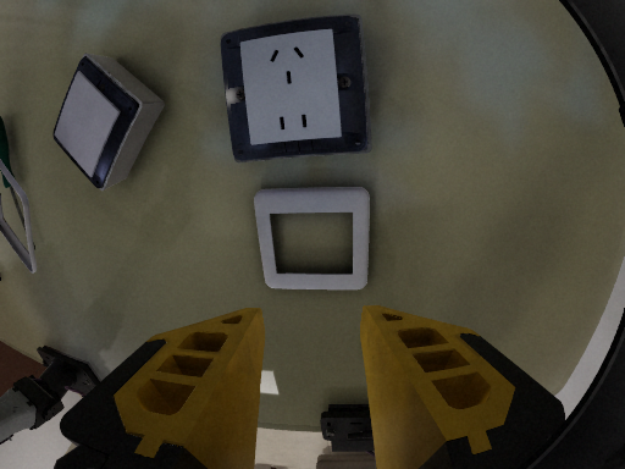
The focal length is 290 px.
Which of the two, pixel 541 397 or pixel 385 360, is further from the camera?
pixel 385 360

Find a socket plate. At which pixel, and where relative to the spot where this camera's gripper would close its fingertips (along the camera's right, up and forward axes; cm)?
[275,105], offset (-2.1, 10.2, 5.6)

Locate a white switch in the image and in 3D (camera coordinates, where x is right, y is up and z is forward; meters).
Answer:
(116, 128), at (-0.143, 0.077, 0.168)

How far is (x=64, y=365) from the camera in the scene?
37.2 cm

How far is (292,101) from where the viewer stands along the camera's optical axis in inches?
5.90

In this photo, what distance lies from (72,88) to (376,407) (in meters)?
0.28

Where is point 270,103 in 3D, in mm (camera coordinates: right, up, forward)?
(-24, 74, 151)

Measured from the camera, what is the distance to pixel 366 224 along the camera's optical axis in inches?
8.38

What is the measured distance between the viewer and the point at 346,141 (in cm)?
16.1

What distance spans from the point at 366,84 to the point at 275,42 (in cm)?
5.8

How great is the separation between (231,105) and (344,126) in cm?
7.0

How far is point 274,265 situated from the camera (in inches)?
9.22

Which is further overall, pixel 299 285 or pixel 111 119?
pixel 299 285

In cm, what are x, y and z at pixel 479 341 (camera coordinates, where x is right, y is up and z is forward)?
(4.1, -2.7, 6.0)

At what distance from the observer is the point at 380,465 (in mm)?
64

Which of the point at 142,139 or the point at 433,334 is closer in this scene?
the point at 433,334

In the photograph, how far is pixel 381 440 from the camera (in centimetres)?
6.6

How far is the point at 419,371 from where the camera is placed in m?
0.05

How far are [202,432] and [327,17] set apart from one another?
0.606 feet
